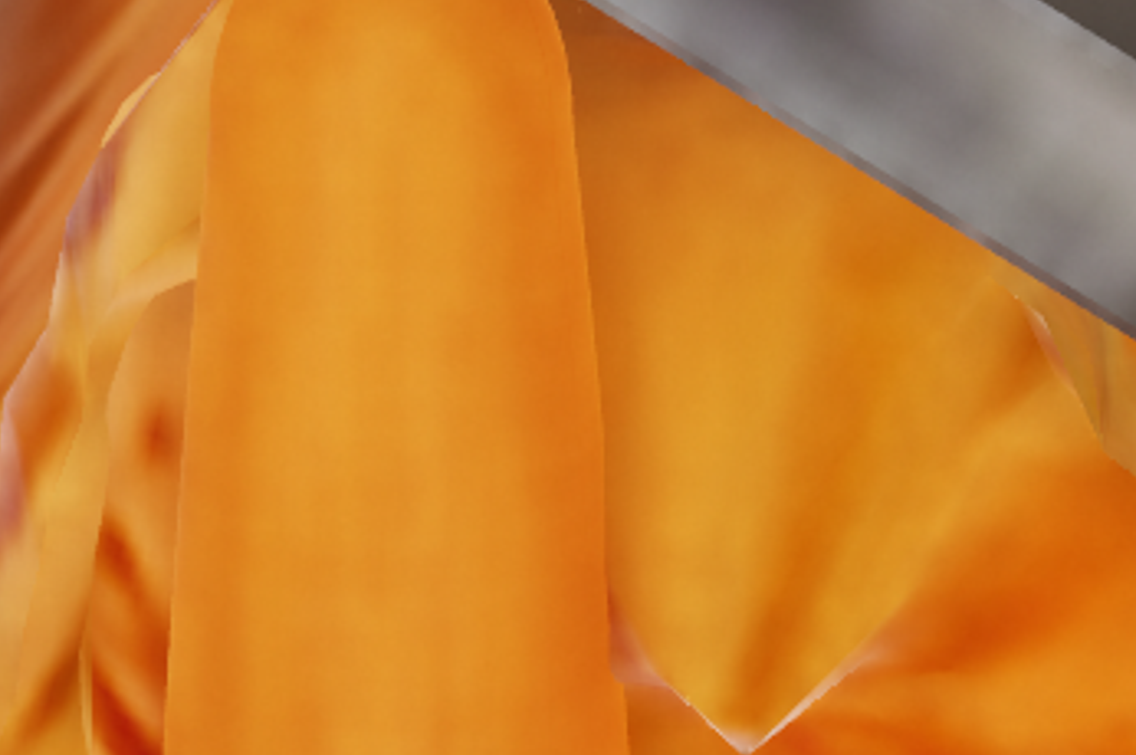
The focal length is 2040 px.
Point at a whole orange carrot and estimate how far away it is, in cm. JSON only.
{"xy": [405, 47], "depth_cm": 16.1}
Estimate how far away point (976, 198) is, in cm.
12.4
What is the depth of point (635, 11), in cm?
12.4
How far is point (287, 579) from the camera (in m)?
0.172
